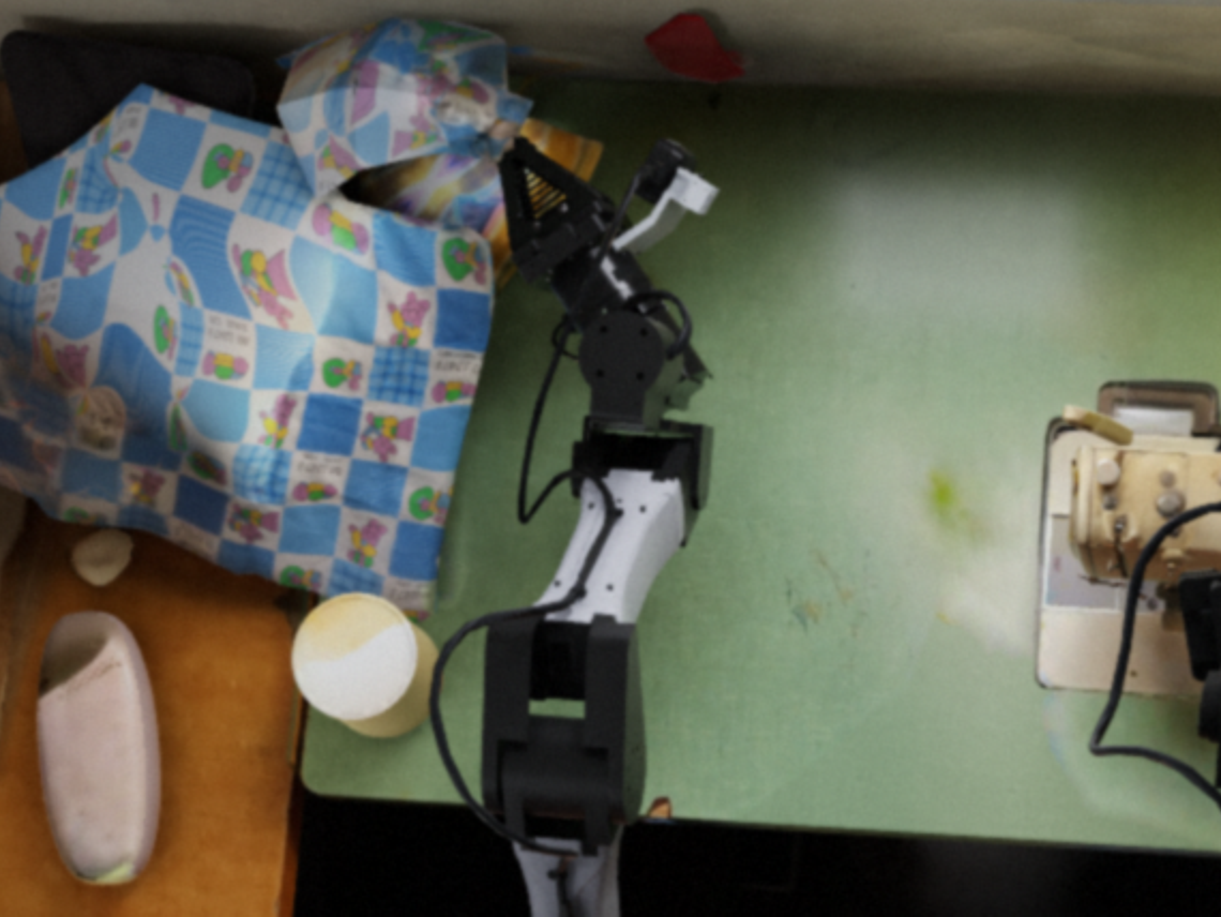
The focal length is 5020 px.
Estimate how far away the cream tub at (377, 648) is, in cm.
333.3
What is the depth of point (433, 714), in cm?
298.8
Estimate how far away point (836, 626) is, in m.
3.365
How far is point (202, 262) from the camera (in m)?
3.371
